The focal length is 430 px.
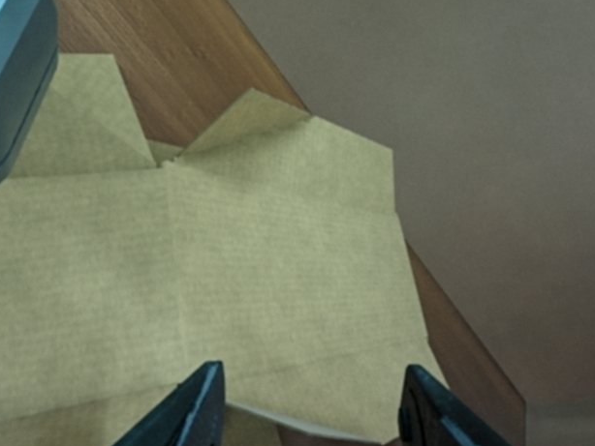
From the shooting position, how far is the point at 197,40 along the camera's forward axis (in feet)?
1.408

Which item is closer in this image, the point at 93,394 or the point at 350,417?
the point at 93,394

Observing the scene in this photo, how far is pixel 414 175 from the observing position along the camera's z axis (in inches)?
20.28

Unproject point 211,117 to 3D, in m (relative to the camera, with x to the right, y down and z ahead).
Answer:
(-0.078, -0.097, 0.406)

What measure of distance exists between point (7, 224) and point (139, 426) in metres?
0.200

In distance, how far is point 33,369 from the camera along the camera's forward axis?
20.1 centimetres

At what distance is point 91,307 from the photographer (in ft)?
0.697

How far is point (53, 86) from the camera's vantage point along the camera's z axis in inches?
8.74

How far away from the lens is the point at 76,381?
0.659 ft

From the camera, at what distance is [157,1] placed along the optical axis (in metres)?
0.410

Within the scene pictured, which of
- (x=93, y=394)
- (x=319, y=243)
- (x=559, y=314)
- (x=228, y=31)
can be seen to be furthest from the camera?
(x=559, y=314)

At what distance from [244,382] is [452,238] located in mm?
399

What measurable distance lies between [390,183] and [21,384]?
307 mm

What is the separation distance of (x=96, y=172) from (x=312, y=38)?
12.36 inches

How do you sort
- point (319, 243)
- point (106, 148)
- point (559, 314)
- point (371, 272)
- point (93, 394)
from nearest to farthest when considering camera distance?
1. point (93, 394)
2. point (106, 148)
3. point (319, 243)
4. point (371, 272)
5. point (559, 314)

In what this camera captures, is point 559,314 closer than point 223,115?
No

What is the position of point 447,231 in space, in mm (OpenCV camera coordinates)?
(193, 11, 543)

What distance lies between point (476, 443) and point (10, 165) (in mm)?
91

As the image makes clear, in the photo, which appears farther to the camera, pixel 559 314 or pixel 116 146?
pixel 559 314

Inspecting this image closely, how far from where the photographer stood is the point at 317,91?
1.648 feet

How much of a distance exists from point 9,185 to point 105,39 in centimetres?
17.9

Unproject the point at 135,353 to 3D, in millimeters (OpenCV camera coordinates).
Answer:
(-77, 63, 207)

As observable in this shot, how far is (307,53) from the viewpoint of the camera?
48.1 centimetres
